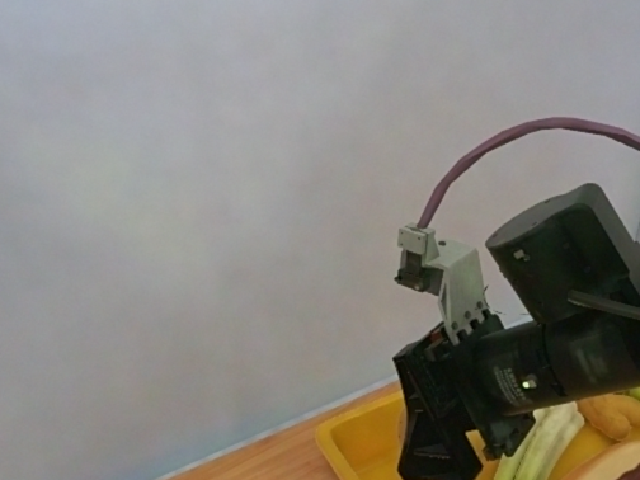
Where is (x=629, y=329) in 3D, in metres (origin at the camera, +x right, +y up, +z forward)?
(0.173, -0.050, 0.300)

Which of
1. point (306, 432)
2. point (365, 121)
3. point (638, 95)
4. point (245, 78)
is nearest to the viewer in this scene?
point (245, 78)

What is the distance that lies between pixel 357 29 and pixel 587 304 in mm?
351

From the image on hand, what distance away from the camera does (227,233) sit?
545mm

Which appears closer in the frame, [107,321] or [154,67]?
[154,67]

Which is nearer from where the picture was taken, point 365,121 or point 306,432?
point 365,121

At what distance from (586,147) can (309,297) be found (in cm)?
44.4

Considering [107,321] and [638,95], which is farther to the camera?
[638,95]

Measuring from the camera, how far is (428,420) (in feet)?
1.295

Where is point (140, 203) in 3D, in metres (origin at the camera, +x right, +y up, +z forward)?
(-0.149, 0.030, 0.497)

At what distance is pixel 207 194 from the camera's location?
0.522 meters

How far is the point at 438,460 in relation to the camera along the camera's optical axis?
0.400 m

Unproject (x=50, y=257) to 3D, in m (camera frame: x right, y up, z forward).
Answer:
(-0.214, -0.014, 0.480)

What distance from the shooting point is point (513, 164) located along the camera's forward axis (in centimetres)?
69.6

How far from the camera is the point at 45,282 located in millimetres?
485

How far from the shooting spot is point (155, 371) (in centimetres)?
56.3

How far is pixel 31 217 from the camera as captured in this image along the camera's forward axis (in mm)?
463

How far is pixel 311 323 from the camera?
24.94 inches

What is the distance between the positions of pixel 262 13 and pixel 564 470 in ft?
1.695

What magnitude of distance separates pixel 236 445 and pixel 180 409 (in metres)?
0.086

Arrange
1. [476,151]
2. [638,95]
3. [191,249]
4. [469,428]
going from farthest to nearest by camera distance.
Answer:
[638,95]
[191,249]
[469,428]
[476,151]

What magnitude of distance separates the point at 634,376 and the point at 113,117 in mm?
411

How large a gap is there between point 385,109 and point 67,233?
312mm
